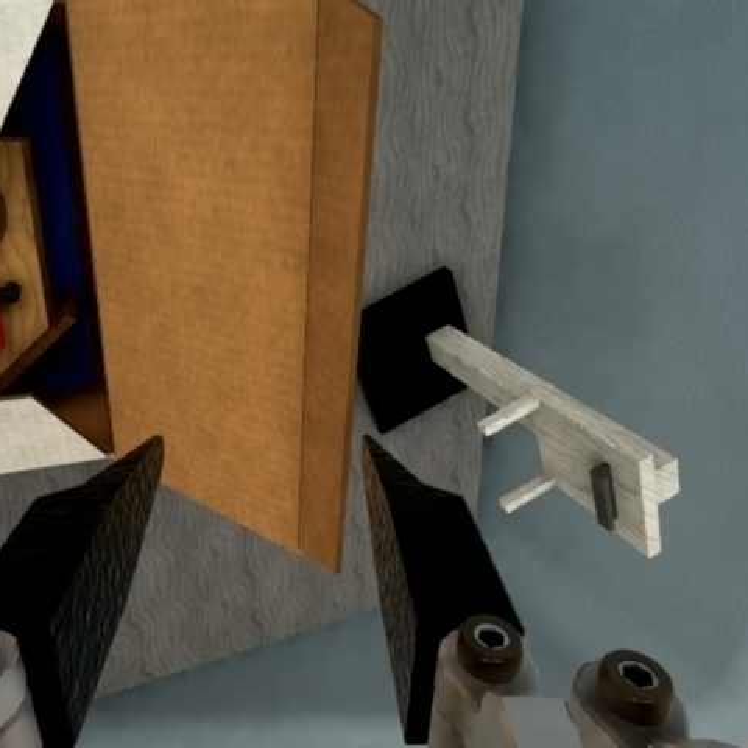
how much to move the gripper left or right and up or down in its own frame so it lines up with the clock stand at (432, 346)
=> 0.117 m to the right / 0.100 m down.
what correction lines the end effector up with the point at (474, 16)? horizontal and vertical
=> 0.129 m to the right / 0.133 m up.
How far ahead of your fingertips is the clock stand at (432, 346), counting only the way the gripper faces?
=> Around 0.338 m.
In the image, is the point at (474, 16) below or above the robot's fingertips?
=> Above.
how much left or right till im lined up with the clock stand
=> 0.117 m to the right.
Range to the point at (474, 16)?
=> Around 0.406 m.
